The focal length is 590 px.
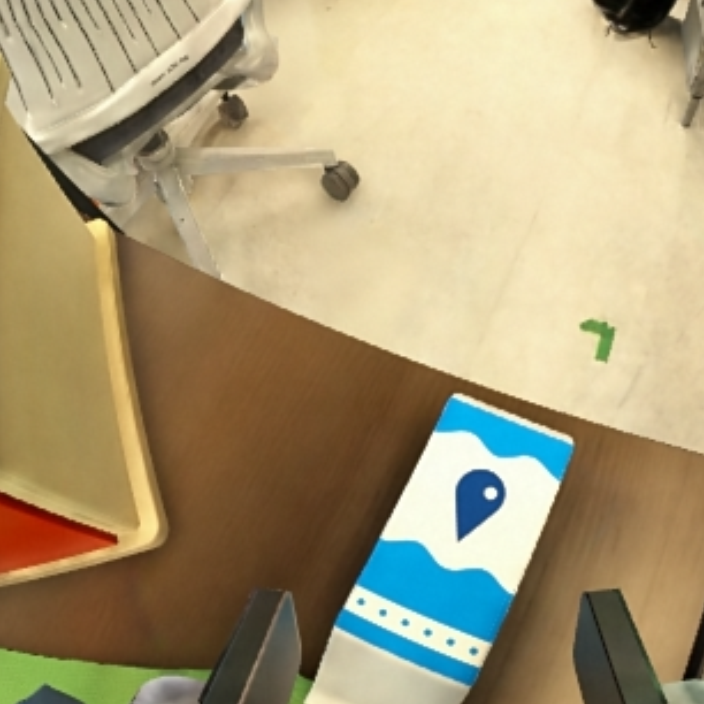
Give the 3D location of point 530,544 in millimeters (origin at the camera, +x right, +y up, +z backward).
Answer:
(45, -53, -148)

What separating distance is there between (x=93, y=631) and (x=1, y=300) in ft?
0.402

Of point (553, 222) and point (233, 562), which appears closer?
point (233, 562)

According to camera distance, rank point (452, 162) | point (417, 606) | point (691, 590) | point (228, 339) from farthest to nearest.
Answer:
point (452, 162)
point (228, 339)
point (691, 590)
point (417, 606)

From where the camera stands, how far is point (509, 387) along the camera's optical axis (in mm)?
943

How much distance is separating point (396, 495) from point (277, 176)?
1.092 m

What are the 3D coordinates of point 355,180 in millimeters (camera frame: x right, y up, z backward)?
(4, 333, -1112)

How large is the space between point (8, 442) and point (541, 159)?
3.880ft

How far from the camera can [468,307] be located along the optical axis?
101.3 centimetres

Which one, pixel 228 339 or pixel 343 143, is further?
pixel 343 143

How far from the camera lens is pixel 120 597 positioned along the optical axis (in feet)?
0.641

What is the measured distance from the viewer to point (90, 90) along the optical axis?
62.9 centimetres

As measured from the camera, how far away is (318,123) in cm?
124.7

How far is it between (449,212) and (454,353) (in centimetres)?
29.7

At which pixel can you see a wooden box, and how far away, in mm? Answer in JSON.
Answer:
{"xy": [10, 470], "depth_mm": 131}

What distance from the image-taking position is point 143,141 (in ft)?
2.419

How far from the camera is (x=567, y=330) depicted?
96.8cm

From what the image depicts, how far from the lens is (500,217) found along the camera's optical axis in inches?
42.57
